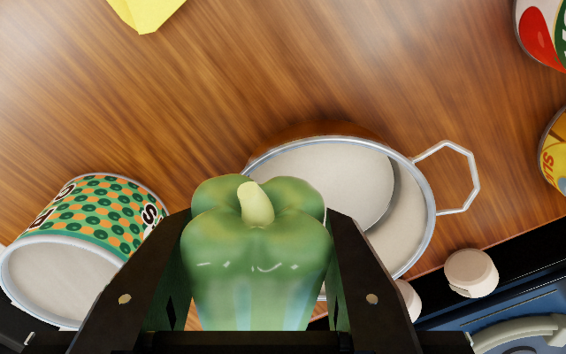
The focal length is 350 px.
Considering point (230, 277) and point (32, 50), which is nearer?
point (230, 277)

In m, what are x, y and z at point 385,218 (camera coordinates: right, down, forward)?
(0.058, 0.023, 0.200)

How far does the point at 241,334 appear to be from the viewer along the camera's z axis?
0.083 m

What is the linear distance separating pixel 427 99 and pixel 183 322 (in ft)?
0.458

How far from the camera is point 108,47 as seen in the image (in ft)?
0.508

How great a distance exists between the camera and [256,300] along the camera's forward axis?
0.102 meters

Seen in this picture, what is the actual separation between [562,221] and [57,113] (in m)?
0.281

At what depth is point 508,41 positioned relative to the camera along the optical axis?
5.97 inches

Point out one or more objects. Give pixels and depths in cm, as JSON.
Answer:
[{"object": "green pepper", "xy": [240, 234], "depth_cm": 9.5}]

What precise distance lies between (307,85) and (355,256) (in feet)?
0.312

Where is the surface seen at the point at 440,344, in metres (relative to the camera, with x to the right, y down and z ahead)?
(0.036, 0.038, 0.080)

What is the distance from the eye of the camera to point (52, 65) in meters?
0.159

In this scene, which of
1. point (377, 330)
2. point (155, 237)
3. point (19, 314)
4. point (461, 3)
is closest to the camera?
point (377, 330)

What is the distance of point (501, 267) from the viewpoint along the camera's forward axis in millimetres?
210

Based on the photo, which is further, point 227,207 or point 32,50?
point 32,50

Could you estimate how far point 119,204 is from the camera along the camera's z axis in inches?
6.85

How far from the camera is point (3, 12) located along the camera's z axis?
0.148 metres

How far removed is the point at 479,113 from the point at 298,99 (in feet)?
0.286
